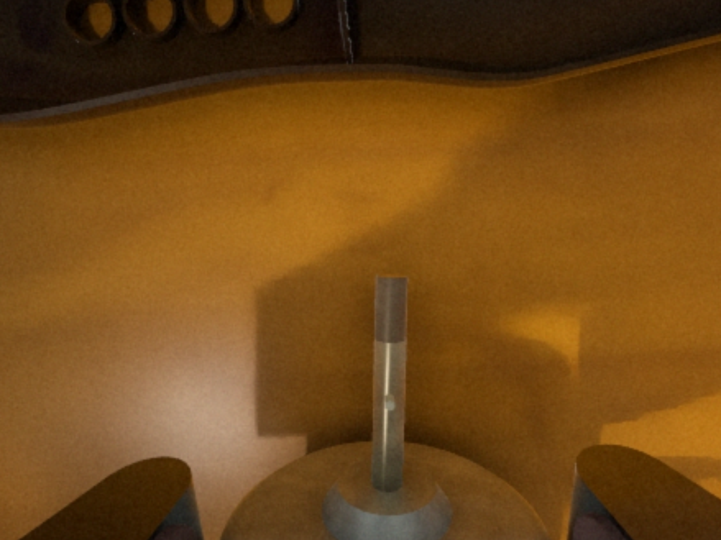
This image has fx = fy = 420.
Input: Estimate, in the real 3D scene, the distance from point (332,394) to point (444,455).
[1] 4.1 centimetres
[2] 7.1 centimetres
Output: [1] 4.1 centimetres
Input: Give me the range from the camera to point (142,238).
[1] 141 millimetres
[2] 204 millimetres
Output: [1] 141 millimetres
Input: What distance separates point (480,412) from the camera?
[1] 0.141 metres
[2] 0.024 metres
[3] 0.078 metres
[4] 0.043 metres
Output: [1] 0.141 metres
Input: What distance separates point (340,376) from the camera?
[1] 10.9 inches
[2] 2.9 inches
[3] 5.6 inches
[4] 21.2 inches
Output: [3] 5.6 inches
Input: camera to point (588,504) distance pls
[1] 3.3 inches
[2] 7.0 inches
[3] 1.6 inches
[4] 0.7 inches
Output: [1] 3.3 inches
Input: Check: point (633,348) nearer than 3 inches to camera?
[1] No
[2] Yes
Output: [1] No
